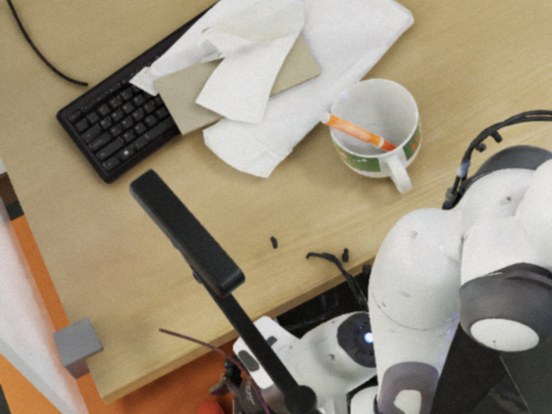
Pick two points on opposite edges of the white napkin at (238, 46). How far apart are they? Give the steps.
Actual span ≈ 12.3 cm
Edges: (202, 30), (281, 65)
Span in the image = sqrt((281 - 202)^2 + (65 - 30)^2) = 86 px
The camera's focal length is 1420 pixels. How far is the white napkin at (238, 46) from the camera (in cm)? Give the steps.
Depth = focal length * actual span / span in the image = 1420 * 12.3 / 86 = 203.1 cm
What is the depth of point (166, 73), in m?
1.99
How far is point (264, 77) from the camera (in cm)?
194.8
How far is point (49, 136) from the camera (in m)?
2.02
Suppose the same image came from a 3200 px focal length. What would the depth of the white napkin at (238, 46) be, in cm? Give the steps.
Depth = focal length * actual span / span in the image = 3200 * 12.3 / 86 = 457.7 cm
